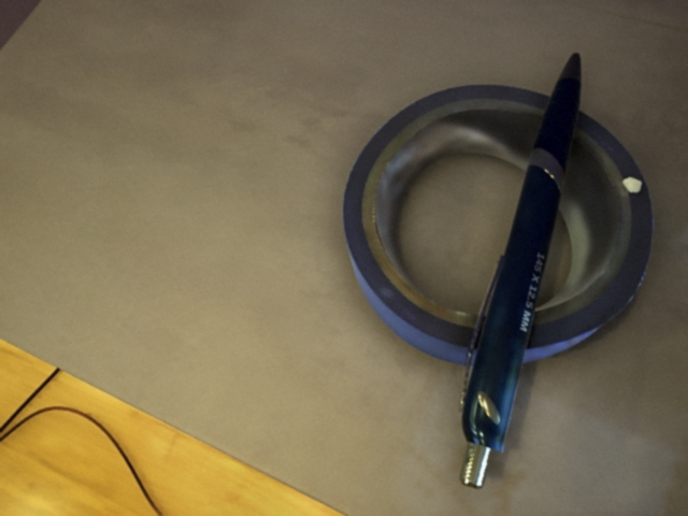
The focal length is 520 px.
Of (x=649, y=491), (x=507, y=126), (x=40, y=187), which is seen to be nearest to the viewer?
(x=649, y=491)

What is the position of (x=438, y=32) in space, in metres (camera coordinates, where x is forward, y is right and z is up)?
(0.224, 0.041, 0.098)

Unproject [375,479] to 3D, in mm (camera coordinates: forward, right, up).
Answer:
(160, 10, -69)

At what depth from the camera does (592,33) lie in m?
0.215

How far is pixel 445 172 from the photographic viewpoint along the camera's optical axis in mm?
198

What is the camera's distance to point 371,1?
23.6 cm

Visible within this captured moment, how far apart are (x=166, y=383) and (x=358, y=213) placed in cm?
8.9

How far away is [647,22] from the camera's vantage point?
21.4 centimetres

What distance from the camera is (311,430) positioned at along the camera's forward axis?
0.549 ft

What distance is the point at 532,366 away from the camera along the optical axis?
16.7 centimetres

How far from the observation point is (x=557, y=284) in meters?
0.177

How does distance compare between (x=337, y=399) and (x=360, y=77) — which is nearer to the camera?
(x=337, y=399)

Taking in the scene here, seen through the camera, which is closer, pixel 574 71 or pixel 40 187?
pixel 574 71

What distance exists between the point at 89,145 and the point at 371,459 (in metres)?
0.173

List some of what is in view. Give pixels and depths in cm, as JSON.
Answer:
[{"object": "blue tape roll", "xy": [515, 120], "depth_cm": 18.0}, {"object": "dark blue pen", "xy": [514, 280], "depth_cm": 14.2}]

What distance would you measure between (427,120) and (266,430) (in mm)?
118

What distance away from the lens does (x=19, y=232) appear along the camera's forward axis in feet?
0.686

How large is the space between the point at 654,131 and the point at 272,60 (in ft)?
0.518
